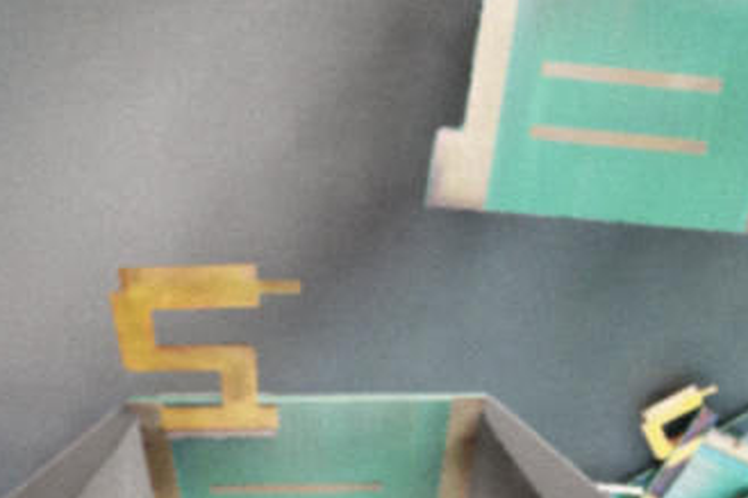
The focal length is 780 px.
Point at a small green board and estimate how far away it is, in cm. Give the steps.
Location: (308, 492)
Edges: (136, 417), (479, 411)
Apparent span = sqrt((479 - 136)**2 + (417 - 411)**2) = 343 px
True span ~ 4.5 cm
Depth = focal length * true span / apparent span = 780 * 4.5 / 343 = 10.2 cm
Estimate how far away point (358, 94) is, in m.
0.177
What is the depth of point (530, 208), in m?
0.107
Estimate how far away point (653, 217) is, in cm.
10.8
